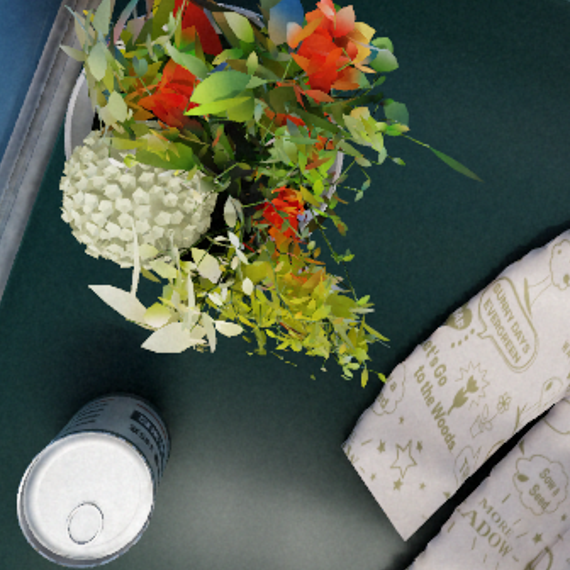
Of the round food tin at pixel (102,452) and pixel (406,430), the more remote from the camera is pixel (406,430).
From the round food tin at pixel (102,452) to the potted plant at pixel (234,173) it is 188 millimetres.
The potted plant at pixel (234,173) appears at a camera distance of 161 millimetres.
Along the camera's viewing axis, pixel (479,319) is 328 millimetres out.
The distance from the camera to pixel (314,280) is 168 millimetres.
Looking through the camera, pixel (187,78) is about 142 millimetres away.
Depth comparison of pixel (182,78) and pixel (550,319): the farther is pixel (550,319).
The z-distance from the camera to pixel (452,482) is 335 millimetres.
